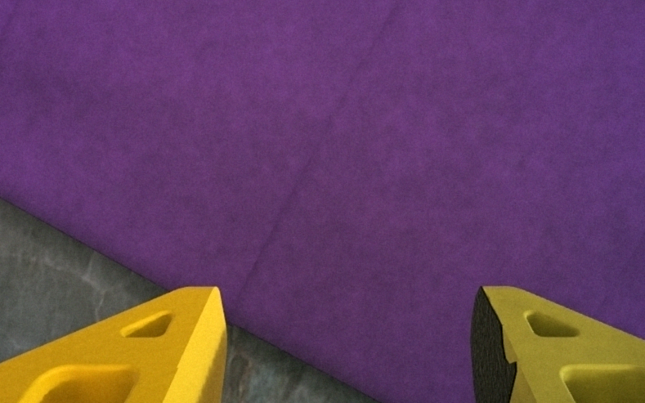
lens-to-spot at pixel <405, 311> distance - 17 cm.
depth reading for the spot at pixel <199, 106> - 17 cm.
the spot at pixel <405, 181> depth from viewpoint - 16 cm.
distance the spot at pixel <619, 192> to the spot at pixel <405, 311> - 5 cm.
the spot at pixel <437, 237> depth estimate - 16 cm.
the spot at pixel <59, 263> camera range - 18 cm.
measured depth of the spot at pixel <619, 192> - 16 cm.
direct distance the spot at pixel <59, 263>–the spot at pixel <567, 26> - 13 cm.
